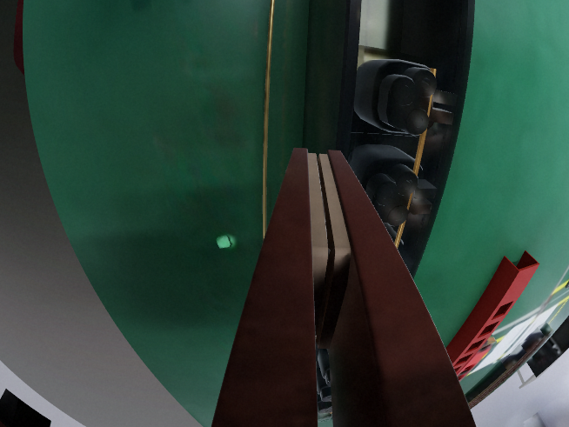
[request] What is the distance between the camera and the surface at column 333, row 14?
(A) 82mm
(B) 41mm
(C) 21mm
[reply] (A)
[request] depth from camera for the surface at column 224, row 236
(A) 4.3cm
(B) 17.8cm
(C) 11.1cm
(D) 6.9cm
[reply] (B)
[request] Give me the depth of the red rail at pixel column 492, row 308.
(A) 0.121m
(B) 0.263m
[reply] (B)
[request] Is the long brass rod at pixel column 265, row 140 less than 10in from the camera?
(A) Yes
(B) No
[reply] (A)
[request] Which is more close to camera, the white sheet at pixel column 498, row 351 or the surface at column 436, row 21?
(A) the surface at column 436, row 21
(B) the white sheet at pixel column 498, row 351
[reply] (A)
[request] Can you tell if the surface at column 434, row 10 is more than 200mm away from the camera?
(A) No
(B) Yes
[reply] (A)
